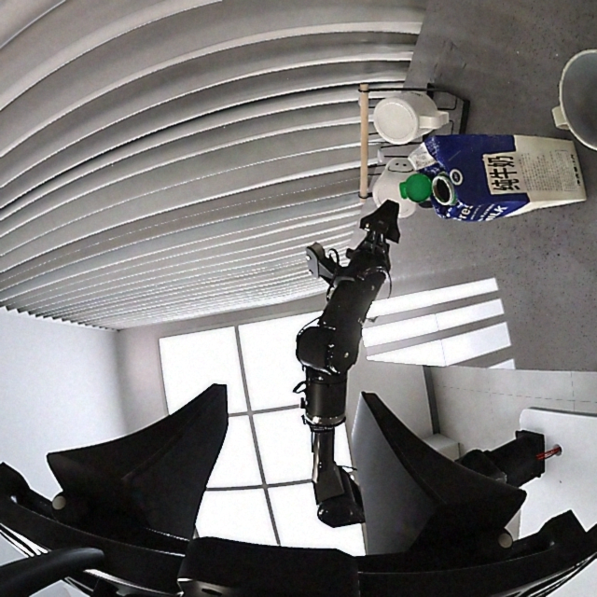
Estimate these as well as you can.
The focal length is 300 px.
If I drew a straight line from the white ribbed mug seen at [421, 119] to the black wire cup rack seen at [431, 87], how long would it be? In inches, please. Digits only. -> 7.9
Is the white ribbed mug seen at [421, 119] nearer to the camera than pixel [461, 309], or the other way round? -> white ribbed mug seen at [421, 119]
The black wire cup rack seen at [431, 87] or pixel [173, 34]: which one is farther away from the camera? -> black wire cup rack seen at [431, 87]
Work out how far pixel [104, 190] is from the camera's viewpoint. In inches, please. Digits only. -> 29.5
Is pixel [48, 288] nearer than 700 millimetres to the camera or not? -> no
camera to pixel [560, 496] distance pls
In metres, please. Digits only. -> 0.308
